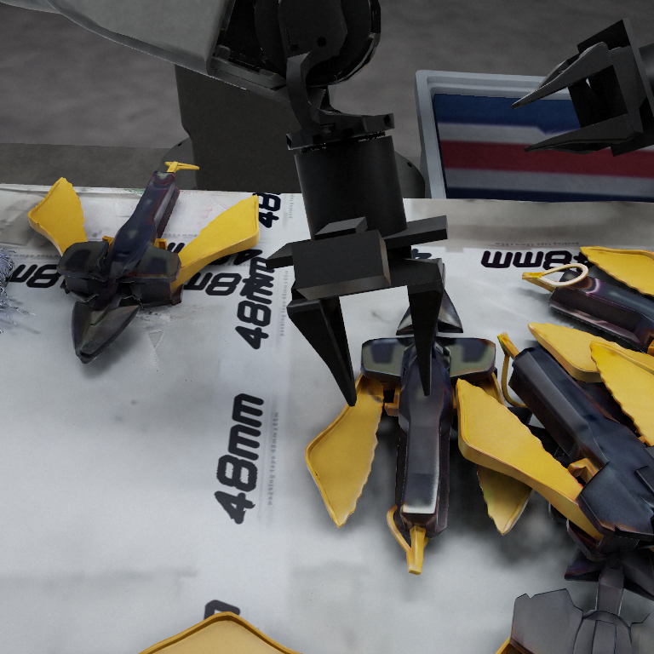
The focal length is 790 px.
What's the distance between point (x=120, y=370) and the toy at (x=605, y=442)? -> 35.0 cm
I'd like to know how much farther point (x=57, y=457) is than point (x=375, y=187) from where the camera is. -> 11.2 cm
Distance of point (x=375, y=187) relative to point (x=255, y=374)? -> 21.8 cm
